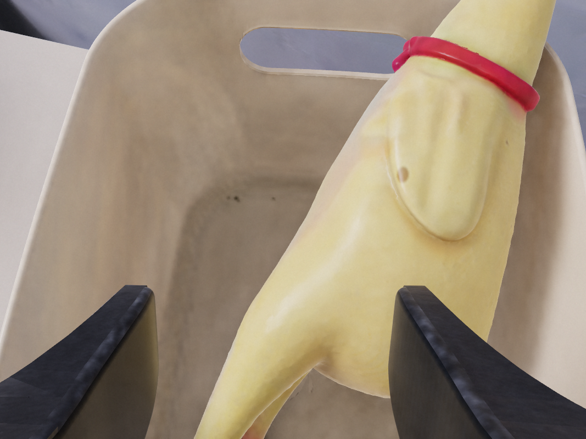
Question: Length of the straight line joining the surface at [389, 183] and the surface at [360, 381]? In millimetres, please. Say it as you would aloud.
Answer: Sixty-eight millimetres

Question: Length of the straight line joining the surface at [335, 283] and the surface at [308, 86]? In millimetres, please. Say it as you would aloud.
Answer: One hundred thirty-two millimetres

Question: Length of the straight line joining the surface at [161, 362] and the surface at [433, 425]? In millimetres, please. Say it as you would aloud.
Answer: Two hundred forty-four millimetres

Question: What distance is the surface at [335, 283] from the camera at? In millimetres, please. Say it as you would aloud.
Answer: One hundred ninety-eight millimetres

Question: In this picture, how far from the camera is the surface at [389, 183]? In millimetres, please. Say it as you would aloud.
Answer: One hundred ninety-nine millimetres

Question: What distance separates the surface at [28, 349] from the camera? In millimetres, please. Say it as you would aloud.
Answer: One hundred ninety-nine millimetres

